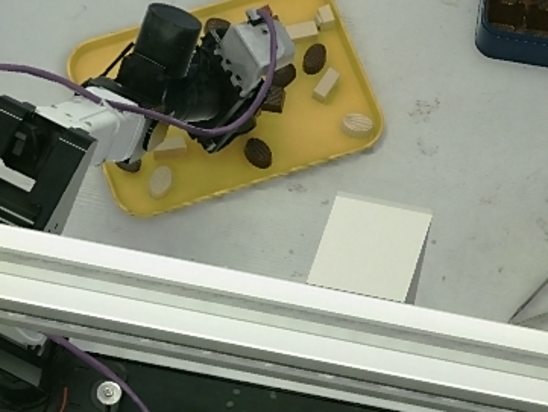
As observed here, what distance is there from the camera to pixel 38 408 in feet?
6.374

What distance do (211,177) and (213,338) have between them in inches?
44.50

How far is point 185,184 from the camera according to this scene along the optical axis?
206.7 cm

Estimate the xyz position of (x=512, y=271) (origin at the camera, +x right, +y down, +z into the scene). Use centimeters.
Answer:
(25.5, 7.0, 204.6)

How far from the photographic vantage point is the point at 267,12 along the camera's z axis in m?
1.899

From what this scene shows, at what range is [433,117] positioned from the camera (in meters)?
2.116

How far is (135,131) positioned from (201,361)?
2.720ft

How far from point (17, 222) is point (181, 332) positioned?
66.9 cm

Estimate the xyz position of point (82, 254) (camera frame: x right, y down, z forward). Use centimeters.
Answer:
(-9.5, 2.4, 96.0)

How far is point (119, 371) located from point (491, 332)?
3.444 feet

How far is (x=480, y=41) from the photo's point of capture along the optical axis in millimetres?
2137

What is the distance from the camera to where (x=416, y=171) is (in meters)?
2.089

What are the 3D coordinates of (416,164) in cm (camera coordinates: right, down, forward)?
(15.6, -4.5, 209.2)

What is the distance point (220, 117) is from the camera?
1.959 metres

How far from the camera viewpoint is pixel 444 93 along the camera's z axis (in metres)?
2.129

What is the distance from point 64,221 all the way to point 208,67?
1.174ft

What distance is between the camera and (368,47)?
7.045 feet

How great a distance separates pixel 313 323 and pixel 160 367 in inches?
40.79
